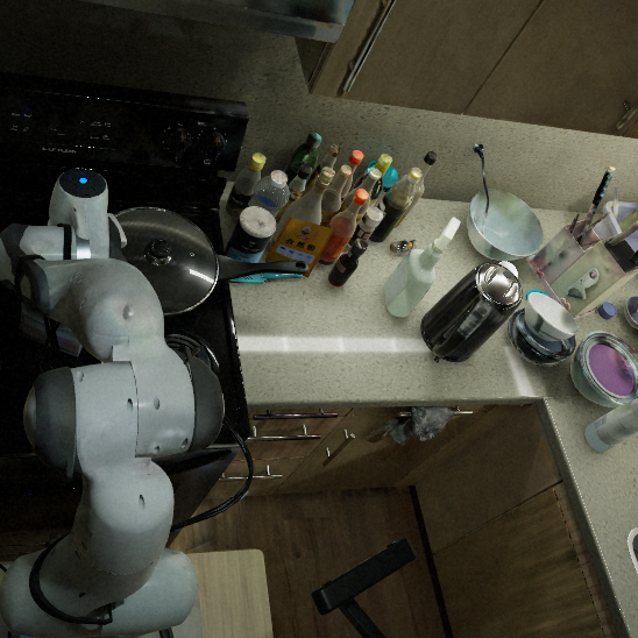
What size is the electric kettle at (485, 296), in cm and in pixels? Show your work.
Actual size ~ 26.9 cm
Edges: (433, 350), (515, 267)
Size in pixels = sqrt((515 - 433)**2 + (350 - 267)**2) = 117 px
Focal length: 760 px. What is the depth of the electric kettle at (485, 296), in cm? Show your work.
Depth = focal length * actual size / size in pixels = 760 * 26.9 / 117 = 174.7 cm
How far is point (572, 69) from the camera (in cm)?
136.5
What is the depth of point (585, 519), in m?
1.727
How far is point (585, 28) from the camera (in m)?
1.286
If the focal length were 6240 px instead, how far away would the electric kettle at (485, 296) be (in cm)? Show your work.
Depth = focal length * actual size / size in pixels = 6240 * 26.9 / 117 = 1434.7 cm
